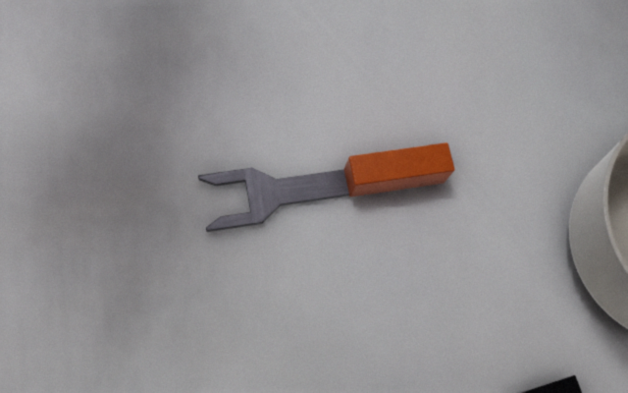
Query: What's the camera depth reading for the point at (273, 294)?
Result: 35.8 cm
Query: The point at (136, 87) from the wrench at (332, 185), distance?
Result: 11.6 cm
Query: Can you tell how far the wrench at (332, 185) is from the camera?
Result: 37.6 cm
